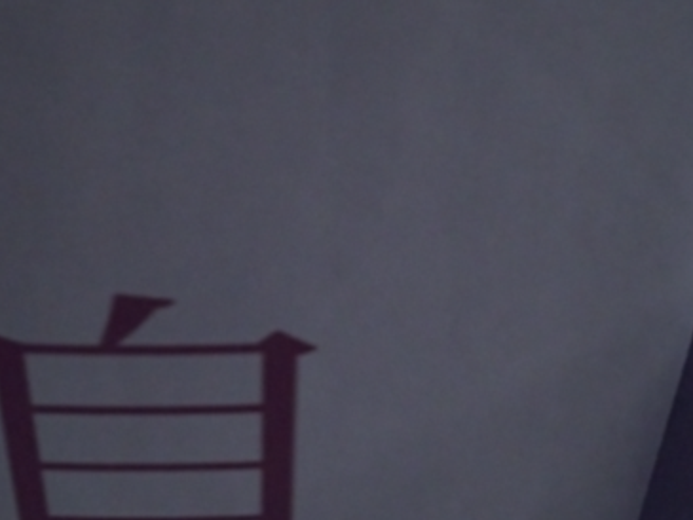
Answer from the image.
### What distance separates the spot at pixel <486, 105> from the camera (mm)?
Its depth is about 38 mm.

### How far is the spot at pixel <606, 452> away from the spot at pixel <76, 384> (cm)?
Just about 2 cm.

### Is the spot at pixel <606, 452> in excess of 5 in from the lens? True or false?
false

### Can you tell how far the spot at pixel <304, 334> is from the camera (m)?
Roughly 0.04 m from the viewpoint.

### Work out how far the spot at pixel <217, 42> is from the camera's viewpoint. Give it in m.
0.04 m from the camera.

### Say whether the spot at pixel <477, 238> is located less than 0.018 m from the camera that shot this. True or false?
false

